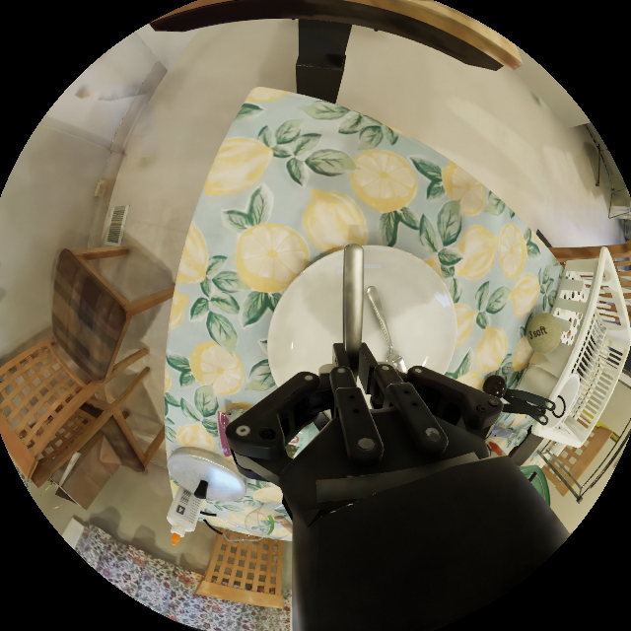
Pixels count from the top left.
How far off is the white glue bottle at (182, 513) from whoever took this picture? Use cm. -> Roughly 27.1 cm from the viewpoint.
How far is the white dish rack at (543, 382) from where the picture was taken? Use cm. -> Roughly 24.2 cm from the viewpoint.
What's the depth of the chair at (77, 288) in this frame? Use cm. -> Around 49.9 cm.
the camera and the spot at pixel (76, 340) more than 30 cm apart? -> Yep
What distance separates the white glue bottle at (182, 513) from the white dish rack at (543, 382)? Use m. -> About 0.684 m apart.
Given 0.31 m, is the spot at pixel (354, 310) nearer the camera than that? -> Yep
